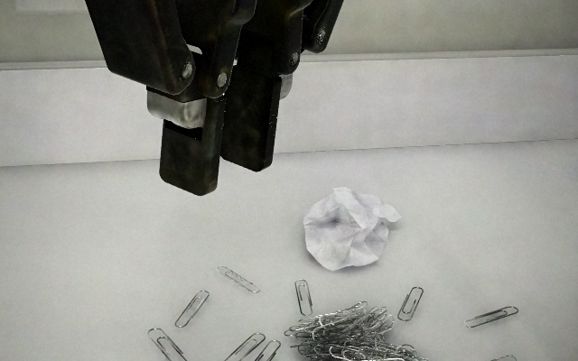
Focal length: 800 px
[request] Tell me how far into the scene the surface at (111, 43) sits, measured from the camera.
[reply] 24.0cm, roughly.
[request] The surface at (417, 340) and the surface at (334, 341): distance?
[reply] About 5.9cm, straight-line.
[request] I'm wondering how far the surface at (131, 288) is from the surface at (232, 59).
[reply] Estimated: 36.7cm.
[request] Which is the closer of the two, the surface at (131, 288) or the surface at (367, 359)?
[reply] The surface at (367, 359) sits closer.
